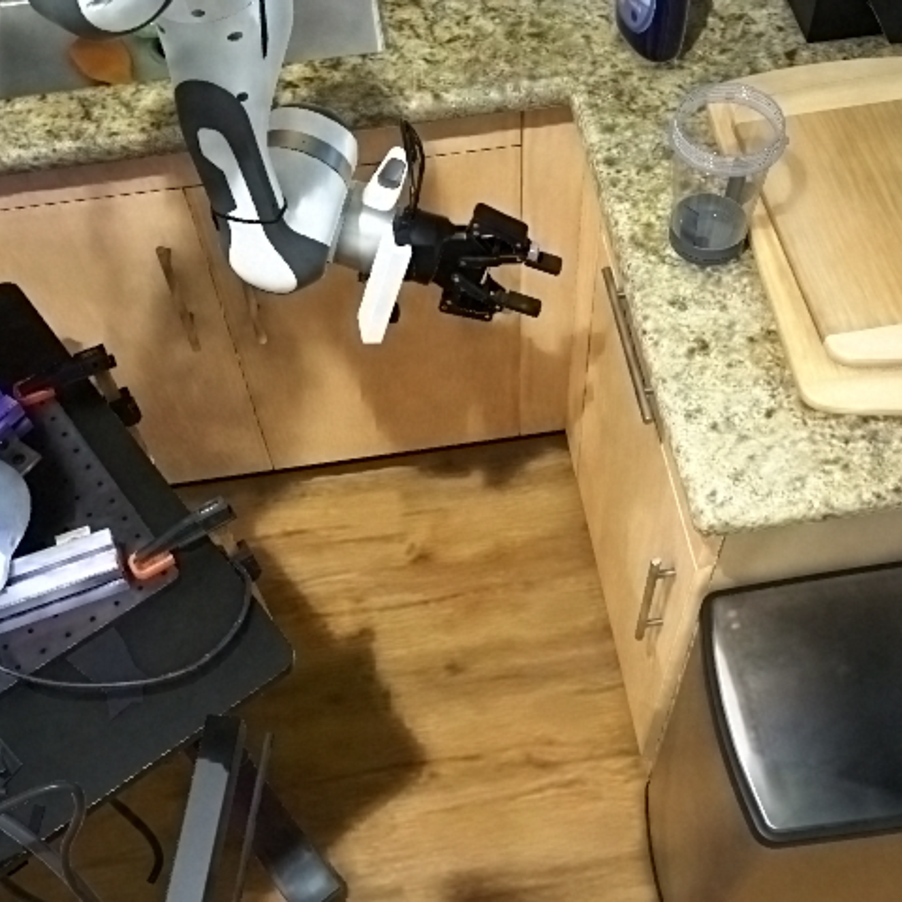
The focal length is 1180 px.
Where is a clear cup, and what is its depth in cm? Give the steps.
Pixel: (709, 124)
Edges: (675, 251), (749, 86)
Span in pixels = √((749 − 675)² + (251 − 86)²) = 181 px
True span ≈ 16.9 cm
Distance = focal length × true span ÷ span in pixels = 1180 × 16.9 ÷ 181 = 110.2 cm
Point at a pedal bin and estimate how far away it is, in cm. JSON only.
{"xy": [857, 762], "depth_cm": 110.3}
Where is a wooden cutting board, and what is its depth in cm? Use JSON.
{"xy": [897, 393], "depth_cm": 105.9}
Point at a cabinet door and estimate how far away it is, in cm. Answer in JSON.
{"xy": [666, 581], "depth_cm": 132.1}
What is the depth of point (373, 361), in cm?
173.3
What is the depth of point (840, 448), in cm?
104.9
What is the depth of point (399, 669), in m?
1.85
